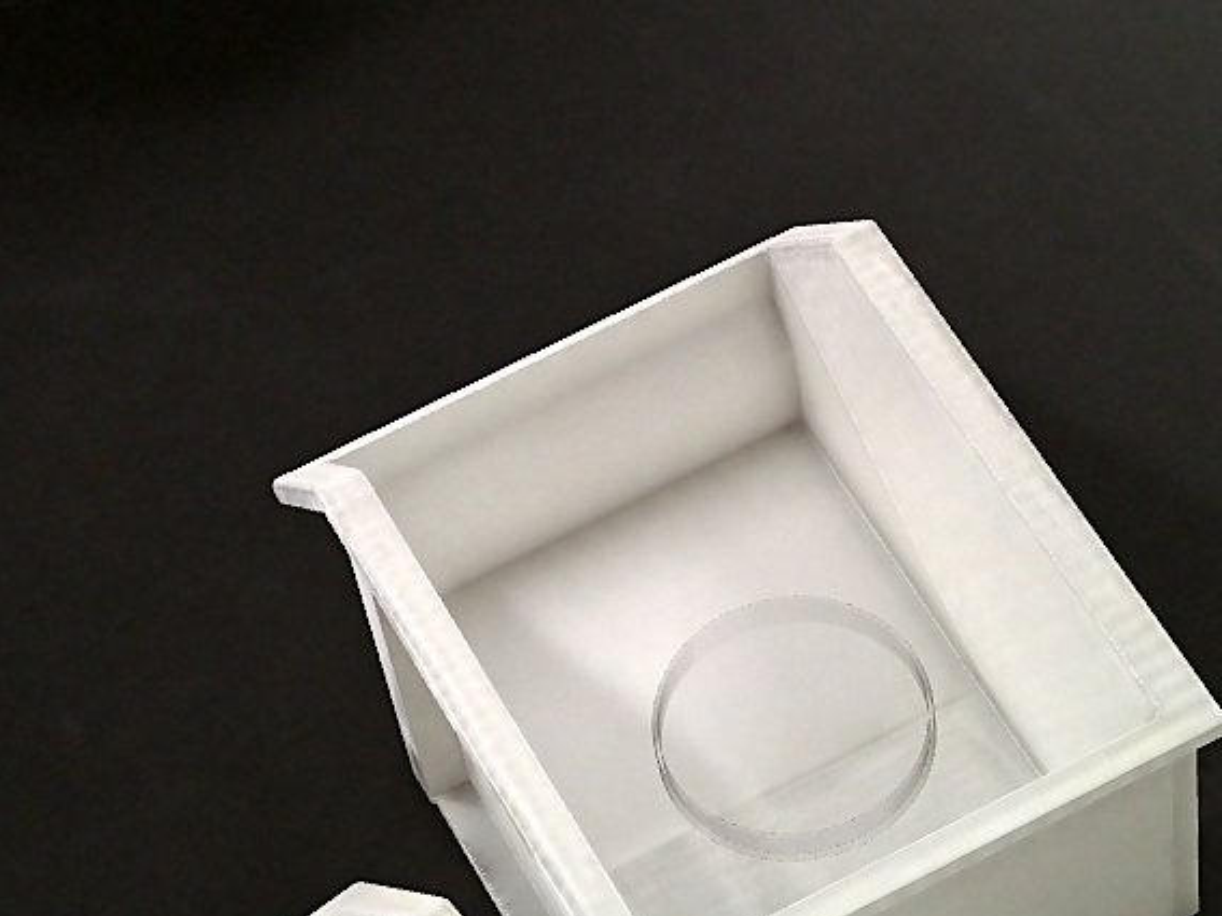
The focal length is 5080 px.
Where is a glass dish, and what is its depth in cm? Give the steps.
Location: (792, 699)
Edge pixels: (653, 729), (935, 729)
Span in pixels = 935 − 653 = 282 px
Physical span ≈ 7.6 cm
Distance from the camera = focal length × physical span ÷ span in pixels = 5080 × 7.6 ÷ 282 = 136.9 cm
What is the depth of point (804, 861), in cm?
131.8
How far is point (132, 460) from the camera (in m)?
1.42
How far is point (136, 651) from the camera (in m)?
1.38
